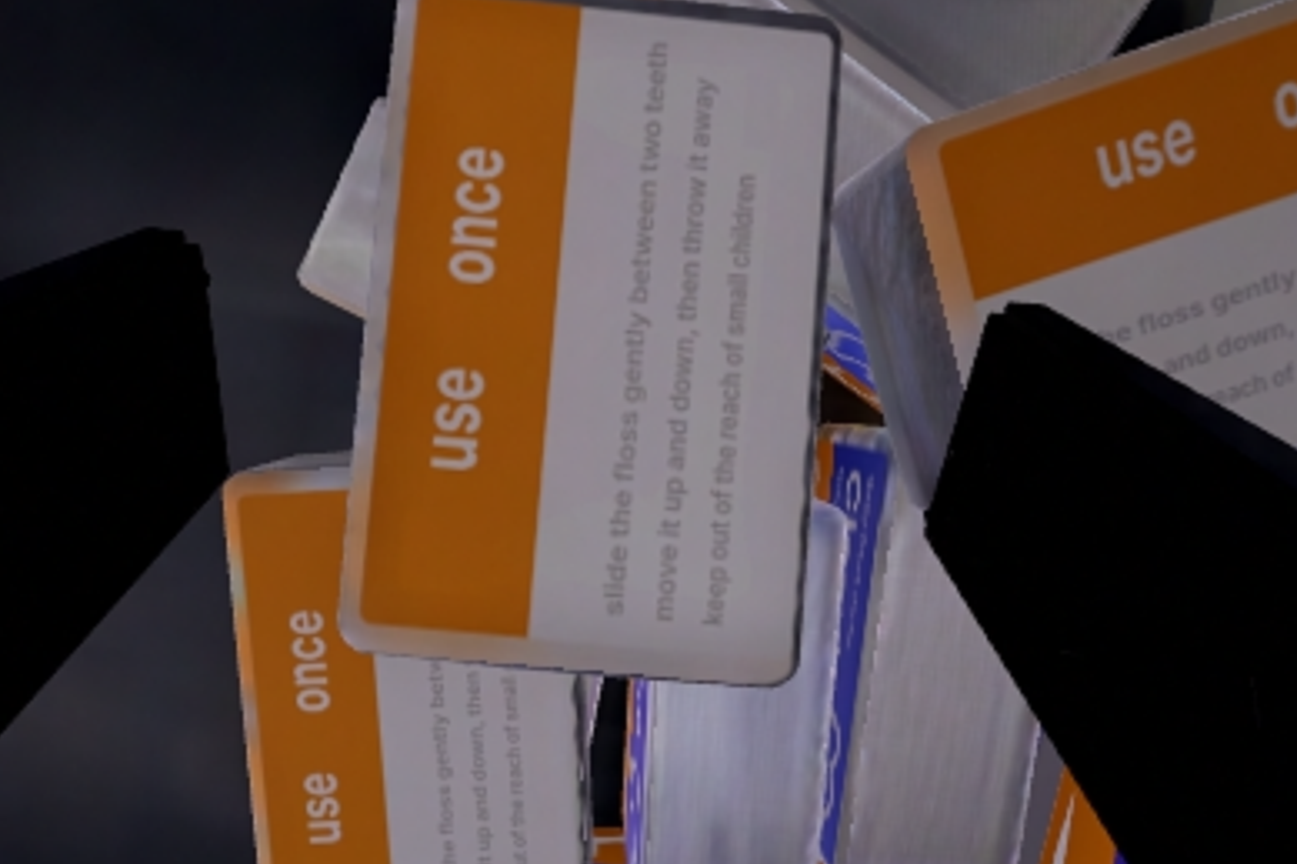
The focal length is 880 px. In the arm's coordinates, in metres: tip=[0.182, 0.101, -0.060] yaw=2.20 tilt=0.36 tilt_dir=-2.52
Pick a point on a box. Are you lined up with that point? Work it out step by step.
Box: at (551, 325)
Where the gripper would land: (585, 396)
Gap right in the picture ≈ -0.004 m
Gap up in the picture ≈ 0.008 m
Picture right, in the arm's axes = (cos(yaw), sin(yaw)) = (cos(2.20), sin(2.20)) = (-0.589, 0.808)
Picture up, in the arm's axes = (-sin(yaw), cos(yaw)) = (-0.808, -0.589)
Move = gap right * picture right + gap up * picture up = -0.004 * (-0.589, 0.808) + 0.008 * (-0.808, -0.589) = (-0.004, -0.008) m
New position = tip + move = (0.182, 0.101) + (-0.004, -0.008) = (0.178, 0.093) m
Length of the move = sqrt((-0.004)^2 + (-0.008)^2) = 0.009 m
Lined up (within 0.02 m)? 0.009 < 0.02, so yes
